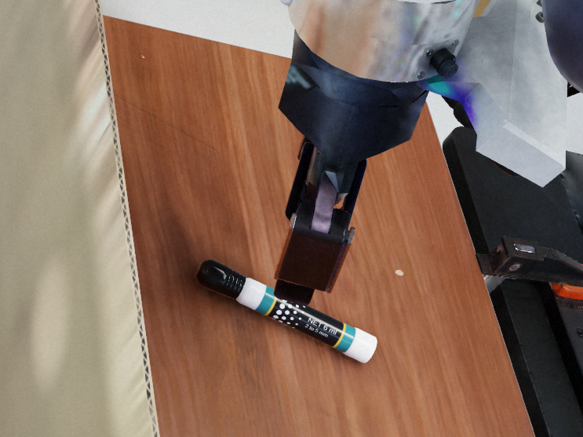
Between the backboard located at (30, 43) and the spot at pixel (364, 248), the lens is nearest to the backboard located at (30, 43).
The z-distance from the camera to the bar clamp located at (556, 264) is 91.9cm.
The scene depth at the spot at pixel (172, 85) is 86.2cm.
In this image, the depth of the spot at pixel (136, 347) is roughly 50.2cm.
A straight line from the bar clamp located at (556, 264) to the spot at pixel (513, 0) would be 32.1cm long.
The camera sees the spot at pixel (320, 140) at a depth of 62.7cm.
The spot at pixel (513, 0) has a depth from the camera of 64.4cm.
The range from the camera to the spot at pixel (434, 201) is 92.1cm.
